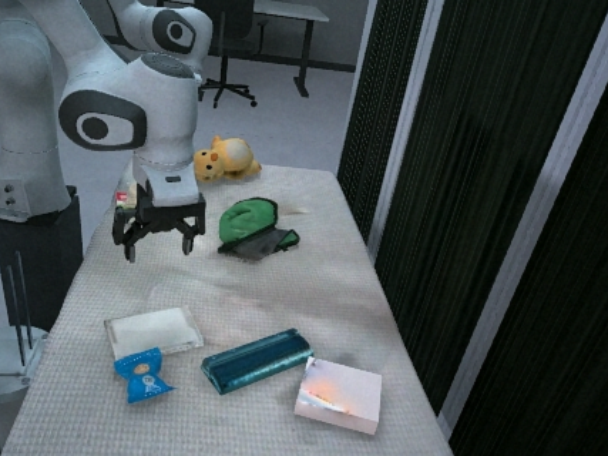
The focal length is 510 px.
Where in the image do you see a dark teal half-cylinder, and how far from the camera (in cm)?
(296,349), 84.4 cm

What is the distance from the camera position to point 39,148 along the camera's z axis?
3.405 feet

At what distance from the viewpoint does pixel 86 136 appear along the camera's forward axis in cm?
64.9

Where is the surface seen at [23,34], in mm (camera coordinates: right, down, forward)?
(-500, -343, 894)

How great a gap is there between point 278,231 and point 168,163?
1.683 ft

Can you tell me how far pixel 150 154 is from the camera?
2.300ft

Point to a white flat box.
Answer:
(151, 328)

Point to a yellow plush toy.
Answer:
(225, 164)

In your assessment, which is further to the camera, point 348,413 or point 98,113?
point 348,413

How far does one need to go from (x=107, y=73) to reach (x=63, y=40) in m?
0.10

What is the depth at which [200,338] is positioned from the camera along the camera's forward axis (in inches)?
33.34

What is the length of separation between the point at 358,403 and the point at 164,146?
1.526 feet

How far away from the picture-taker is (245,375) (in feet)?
2.57

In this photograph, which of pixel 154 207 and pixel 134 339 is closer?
pixel 154 207

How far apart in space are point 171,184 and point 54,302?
68.7cm

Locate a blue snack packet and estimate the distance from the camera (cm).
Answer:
(137,369), 73.6 cm

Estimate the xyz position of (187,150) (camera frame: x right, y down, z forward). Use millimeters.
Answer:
(-167, -111, 721)

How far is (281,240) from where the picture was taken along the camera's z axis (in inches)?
45.25

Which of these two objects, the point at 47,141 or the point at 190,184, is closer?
the point at 190,184

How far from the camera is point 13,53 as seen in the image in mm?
872

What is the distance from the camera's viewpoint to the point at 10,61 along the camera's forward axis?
2.868 feet
